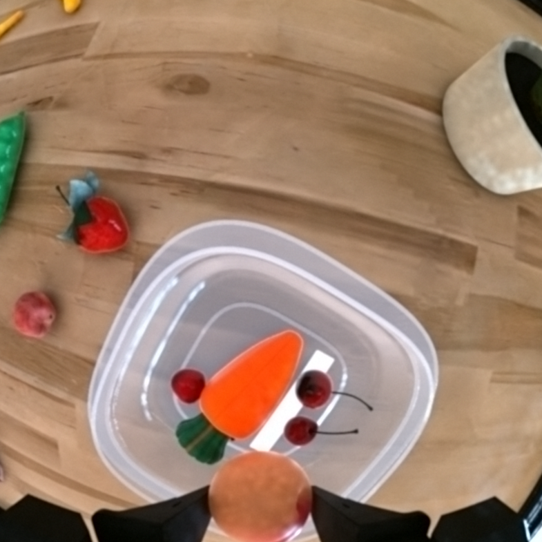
Q: Determine the additional camera distance of the dark red cherry at pixel (297, 429) over the peach at pixel (250, 502). I need it in m. Answer in a sentence.
A: Relative to the camera, the dark red cherry at pixel (297, 429) is deeper than the peach at pixel (250, 502) by 0.062 metres.
Q: what is distance between pixel (402, 472) and the peach at pixel (250, 502)
I need it in m. Answer in a sentence.
A: Measured point to point, pixel (402, 472) and the peach at pixel (250, 502) are 0.160 metres apart.
Q: I want to know how far the orange carrot at pixel (256, 398) is from the camera. I need it in m. Answer in a sentence.
A: The orange carrot at pixel (256, 398) appears at a camera distance of 0.149 metres.
Q: Could you work out the distance between the red strawberry at pixel (90, 227) and the orange carrot at pixel (256, 398), in m? Answer in a sentence.
A: Measured point to point, the red strawberry at pixel (90, 227) and the orange carrot at pixel (256, 398) are 0.129 metres apart.
